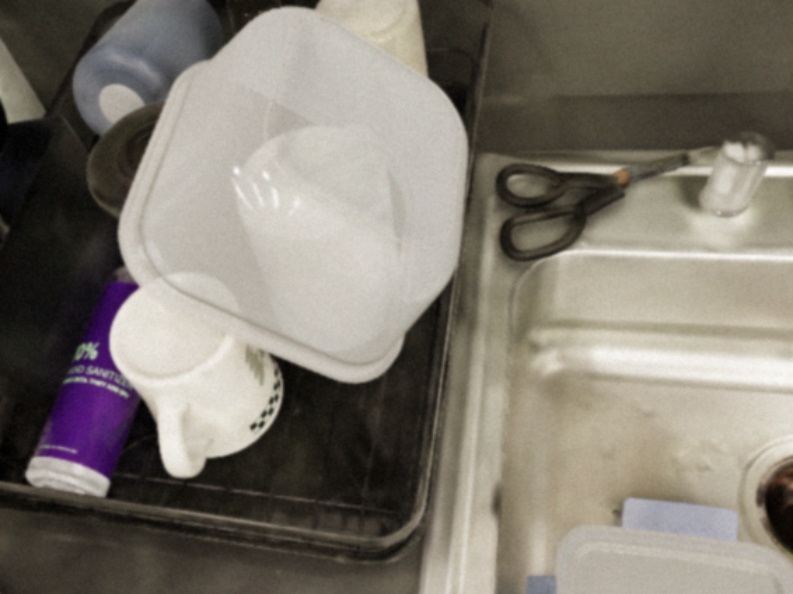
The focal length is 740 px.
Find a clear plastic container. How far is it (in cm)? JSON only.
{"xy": [264, 202], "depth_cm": 32.2}
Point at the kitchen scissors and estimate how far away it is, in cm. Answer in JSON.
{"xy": [605, 187], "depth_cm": 54.1}
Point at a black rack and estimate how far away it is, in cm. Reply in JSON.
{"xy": [421, 467], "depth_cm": 34.3}
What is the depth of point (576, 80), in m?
0.60
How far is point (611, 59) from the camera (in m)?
0.58
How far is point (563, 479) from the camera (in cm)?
57.6
